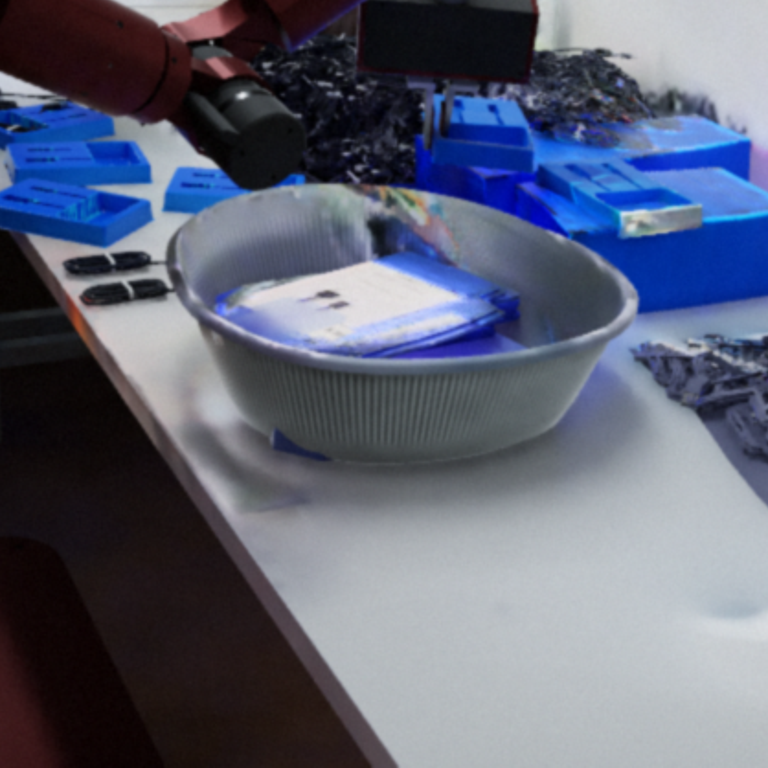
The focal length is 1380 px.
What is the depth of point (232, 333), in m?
0.964
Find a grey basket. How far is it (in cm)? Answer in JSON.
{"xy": [392, 429], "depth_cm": 99.4}
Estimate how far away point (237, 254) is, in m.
1.191
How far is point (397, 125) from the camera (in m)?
1.603
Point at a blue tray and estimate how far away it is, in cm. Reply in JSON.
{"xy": [620, 177], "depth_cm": 139.2}
